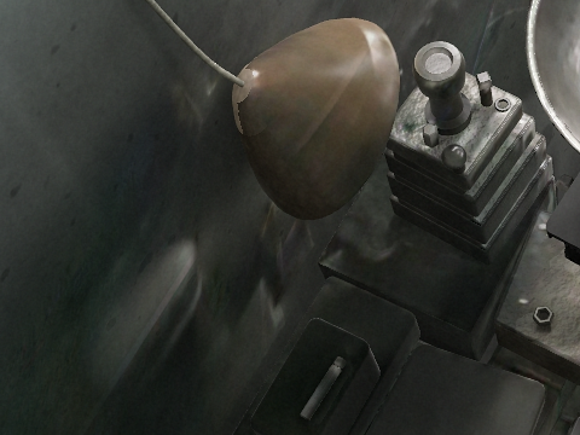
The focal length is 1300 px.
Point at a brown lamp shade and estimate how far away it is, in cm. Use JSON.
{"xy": [318, 132], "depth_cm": 88.5}
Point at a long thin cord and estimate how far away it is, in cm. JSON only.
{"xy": [152, 5], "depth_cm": 80.2}
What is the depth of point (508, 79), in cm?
153.0
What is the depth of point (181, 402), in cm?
108.3
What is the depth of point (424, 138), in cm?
92.9
